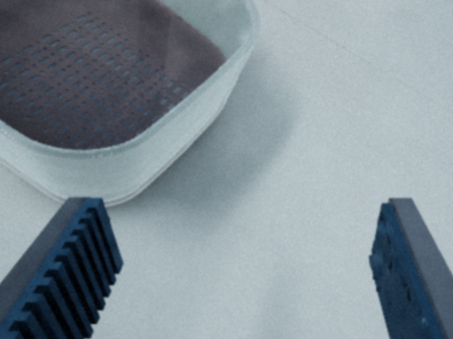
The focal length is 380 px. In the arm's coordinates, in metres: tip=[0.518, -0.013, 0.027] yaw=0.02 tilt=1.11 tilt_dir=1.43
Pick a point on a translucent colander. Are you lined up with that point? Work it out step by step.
Translucent colander: pixel (196, 7)
Spot straight below the gripper: (186, 305)
Gap right in the picture ≈ -0.018 m, ignoring height (the point only appears right of the landing spot because of the viewpoint)
Gap up in the picture ≈ 0.177 m
Picture right, in the arm's axes = (cos(yaw), sin(yaw)) = (cos(0.02), sin(0.02)) = (1.000, 0.020)
Picture up, in the arm's axes = (-sin(yaw), cos(yaw)) = (-0.020, 1.000)
Move = gap right × picture right + gap up × picture up = -0.018 × (1.000, 0.020) + 0.177 × (-0.020, 1.000) = (-0.022, 0.177) m
Target = tip + move = (0.518, -0.013) + (-0.022, 0.177) = (0.496, 0.164) m
Length of the move = √((-0.022)² + 0.177²) = 0.178 m
Lined up (within 0.02 m)? 0.178 ≥ 0.02, so no
